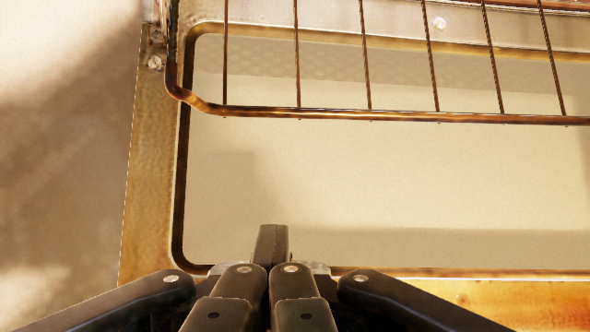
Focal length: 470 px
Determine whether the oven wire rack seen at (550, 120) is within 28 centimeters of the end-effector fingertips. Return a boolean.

True

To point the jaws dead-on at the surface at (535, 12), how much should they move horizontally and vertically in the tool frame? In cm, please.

Move 16.1 centimeters right and 9.5 centimeters up.

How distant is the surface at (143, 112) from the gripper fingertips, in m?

The surface at (143, 112) is 0.117 meters away.

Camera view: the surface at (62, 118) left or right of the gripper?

Should be left.

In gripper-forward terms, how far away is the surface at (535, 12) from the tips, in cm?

Roughly 15.6 centimeters.

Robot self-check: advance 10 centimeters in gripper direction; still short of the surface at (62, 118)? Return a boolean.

True

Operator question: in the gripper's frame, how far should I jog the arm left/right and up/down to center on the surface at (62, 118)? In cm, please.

You'd move 14.7 centimeters left and 2.8 centimeters up.

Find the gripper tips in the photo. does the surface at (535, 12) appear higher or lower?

The surface at (535, 12) is higher in the photo.

